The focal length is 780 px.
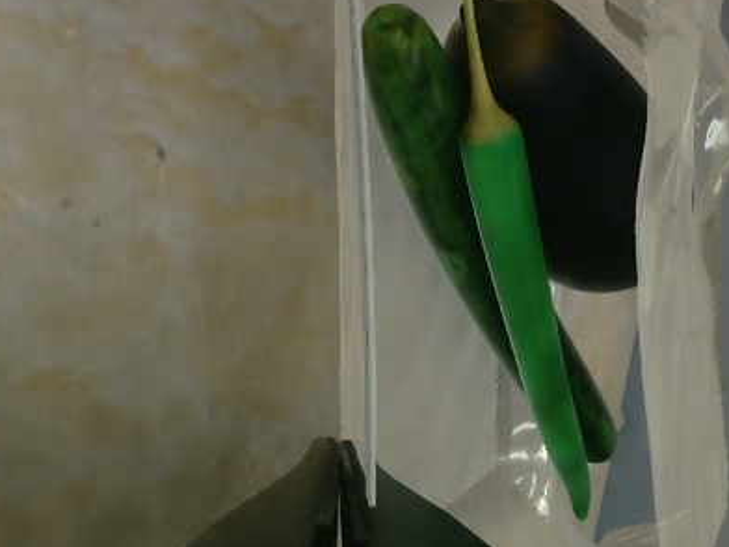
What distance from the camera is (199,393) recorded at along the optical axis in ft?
0.79

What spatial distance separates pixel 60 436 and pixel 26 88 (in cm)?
9.2

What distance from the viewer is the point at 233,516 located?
134mm

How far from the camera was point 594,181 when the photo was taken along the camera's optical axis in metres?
0.25

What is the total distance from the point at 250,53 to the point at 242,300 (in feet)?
0.26

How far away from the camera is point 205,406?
0.791 ft

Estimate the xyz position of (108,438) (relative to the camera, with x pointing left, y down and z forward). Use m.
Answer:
(0.072, 0.046, 0.218)

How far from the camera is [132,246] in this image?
0.725 feet

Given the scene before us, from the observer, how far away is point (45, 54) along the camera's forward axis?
0.20 m

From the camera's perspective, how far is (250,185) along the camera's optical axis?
25.0 centimetres

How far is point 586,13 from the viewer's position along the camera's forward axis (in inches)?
15.67

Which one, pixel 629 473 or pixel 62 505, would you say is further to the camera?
pixel 629 473

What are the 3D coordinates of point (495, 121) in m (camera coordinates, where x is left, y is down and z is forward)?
(-0.036, -0.042, 0.217)

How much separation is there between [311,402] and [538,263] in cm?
9.2

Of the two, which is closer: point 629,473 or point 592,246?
point 592,246

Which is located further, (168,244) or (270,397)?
(270,397)

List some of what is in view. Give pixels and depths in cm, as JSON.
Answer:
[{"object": "long green pepper", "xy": [488, 164], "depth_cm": 22.1}]

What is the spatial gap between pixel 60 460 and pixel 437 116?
0.14 metres
